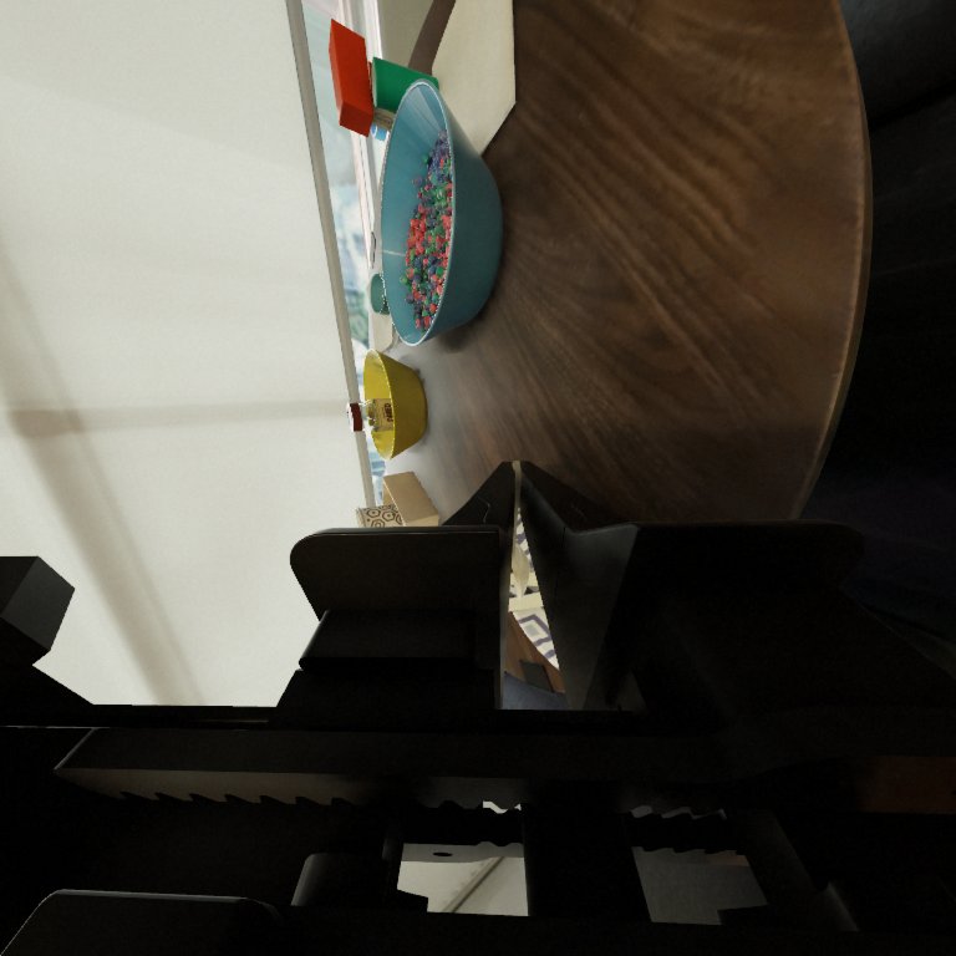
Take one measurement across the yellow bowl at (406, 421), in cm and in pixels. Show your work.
True size ≈ 14.0 cm
Opposite edges: (387, 356), (405, 450)
Size in the image = √((405 - 387)² + (450 - 356)²) = 96 px
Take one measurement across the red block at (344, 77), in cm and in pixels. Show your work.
True size ≈ 3.5 cm
Opposite edges: (332, 79), (368, 75)
Size in the image = √((368 - 332)² + (79 - 75)²) = 36 px
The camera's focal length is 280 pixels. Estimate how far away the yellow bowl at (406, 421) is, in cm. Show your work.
Distance from the camera = focal length · true size / size in the image = 280 · 14.0 / 96 = 40.8 cm
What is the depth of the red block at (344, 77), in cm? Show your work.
Distance from the camera = focal length · true size / size in the image = 280 · 3.5 / 36 = 27.2 cm
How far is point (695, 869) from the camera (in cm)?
72.0
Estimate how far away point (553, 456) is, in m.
0.241
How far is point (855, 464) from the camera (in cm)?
74.3
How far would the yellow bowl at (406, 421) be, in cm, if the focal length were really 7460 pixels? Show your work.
Distance from the camera = focal length · true size / size in the image = 7460 · 14.0 / 96 = 1087.9 cm
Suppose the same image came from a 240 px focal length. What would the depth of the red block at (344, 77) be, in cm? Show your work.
Distance from the camera = focal length · true size / size in the image = 240 · 3.5 / 36 = 23.3 cm
